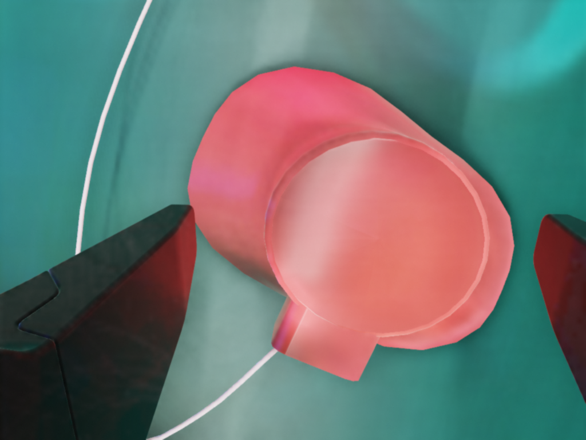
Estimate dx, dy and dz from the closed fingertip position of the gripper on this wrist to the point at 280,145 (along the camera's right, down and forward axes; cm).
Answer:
(-1.6, -1.9, 1.8)

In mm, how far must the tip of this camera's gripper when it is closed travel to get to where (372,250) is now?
3

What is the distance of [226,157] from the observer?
0.141m

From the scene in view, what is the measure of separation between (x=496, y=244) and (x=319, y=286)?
2.18 inches

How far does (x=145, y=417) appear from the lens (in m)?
0.089

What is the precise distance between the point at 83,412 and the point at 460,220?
2.80 inches

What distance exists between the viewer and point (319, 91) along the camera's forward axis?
13.7cm

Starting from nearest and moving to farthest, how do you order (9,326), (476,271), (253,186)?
1. (9,326)
2. (476,271)
3. (253,186)

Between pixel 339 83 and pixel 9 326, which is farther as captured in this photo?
pixel 339 83

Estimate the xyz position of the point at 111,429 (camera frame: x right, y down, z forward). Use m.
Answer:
(-0.023, 0.027, 0.077)

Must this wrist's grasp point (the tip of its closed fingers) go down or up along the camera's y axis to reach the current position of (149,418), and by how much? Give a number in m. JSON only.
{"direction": "down", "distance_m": 0.027}

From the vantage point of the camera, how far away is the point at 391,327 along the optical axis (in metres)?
0.113

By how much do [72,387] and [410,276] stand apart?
65 millimetres

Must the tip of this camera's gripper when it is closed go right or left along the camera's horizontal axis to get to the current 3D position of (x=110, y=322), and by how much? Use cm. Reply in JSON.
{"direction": "left", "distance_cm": 3.6}

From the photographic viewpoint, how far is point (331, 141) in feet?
0.356

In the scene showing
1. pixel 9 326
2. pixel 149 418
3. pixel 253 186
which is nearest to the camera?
pixel 9 326

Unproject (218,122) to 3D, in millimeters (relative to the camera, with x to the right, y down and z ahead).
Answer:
(-18, -23, 145)

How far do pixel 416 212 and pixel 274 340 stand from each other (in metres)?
0.036

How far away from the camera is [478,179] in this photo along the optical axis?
5.72 inches

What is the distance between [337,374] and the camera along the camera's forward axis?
4.50 inches

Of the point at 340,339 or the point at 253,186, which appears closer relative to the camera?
the point at 340,339

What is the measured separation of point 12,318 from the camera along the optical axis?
0.214 ft

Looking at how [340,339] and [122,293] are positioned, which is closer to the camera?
[122,293]

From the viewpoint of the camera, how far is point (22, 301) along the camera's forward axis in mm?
69

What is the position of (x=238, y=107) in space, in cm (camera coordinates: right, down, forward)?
(-1.3, -2.6, 14.3)

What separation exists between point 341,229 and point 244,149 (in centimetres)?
3.9
